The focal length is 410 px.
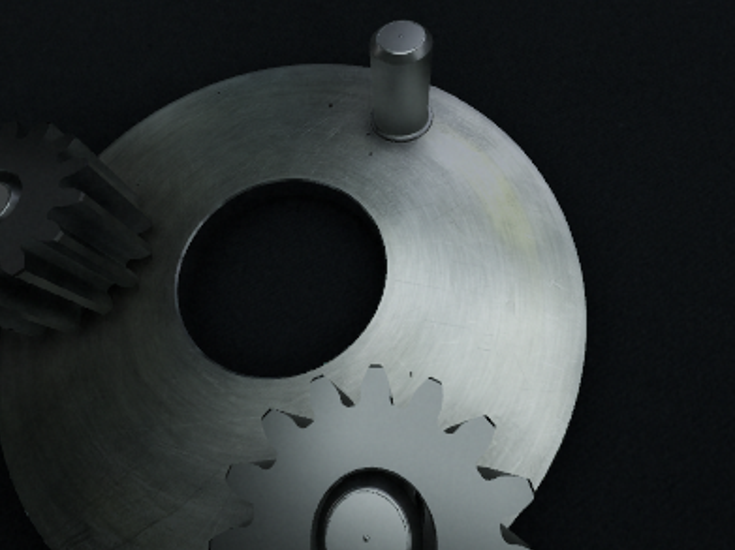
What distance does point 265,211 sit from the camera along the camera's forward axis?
113 millimetres

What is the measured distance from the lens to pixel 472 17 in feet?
0.445

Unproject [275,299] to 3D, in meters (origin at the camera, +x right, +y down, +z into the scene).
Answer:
(-0.023, 0.006, 0.103)

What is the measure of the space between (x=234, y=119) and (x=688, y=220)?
12.3cm

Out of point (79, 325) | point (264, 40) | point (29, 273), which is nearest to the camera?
point (29, 273)

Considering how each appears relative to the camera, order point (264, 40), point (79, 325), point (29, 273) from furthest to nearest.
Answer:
1. point (264, 40)
2. point (79, 325)
3. point (29, 273)

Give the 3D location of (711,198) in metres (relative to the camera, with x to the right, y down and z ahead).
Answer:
(0.086, -0.020, 0.104)

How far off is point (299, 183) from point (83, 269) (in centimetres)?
5.4

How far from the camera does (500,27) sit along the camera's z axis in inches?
5.23

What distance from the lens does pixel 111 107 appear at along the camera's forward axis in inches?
5.23

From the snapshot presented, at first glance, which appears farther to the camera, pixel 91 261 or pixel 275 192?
pixel 275 192

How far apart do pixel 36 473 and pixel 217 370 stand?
40 millimetres

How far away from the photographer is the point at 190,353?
91 mm

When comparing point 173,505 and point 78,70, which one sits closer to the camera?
point 173,505

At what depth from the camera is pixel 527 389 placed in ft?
0.274

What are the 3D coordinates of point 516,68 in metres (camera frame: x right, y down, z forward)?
(0.046, -0.065, 0.125)

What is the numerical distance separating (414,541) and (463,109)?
10.0cm

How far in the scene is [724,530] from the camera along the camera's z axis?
80 mm

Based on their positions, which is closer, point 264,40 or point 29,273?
point 29,273

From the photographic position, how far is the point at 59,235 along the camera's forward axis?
74mm

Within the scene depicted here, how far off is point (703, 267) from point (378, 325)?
7.8 centimetres

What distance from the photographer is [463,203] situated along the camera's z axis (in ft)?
0.328

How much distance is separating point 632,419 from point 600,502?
0.018 meters
